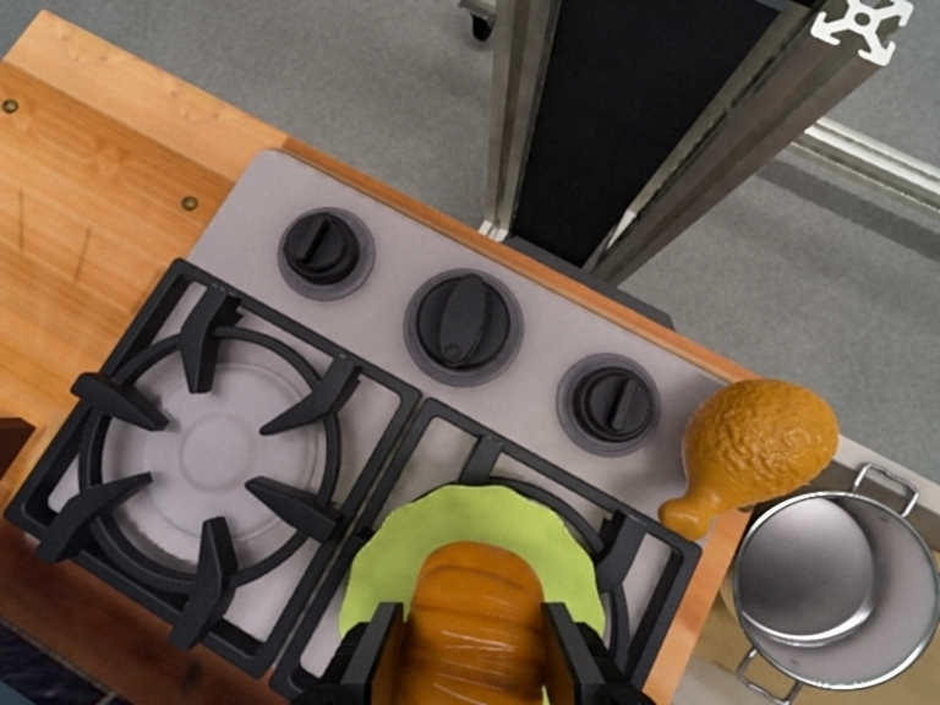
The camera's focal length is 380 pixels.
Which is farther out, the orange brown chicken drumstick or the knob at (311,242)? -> The knob.
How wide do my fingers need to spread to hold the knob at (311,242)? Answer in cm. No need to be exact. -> About 5 centimetres.
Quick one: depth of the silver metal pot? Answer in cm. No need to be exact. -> About 23 centimetres.
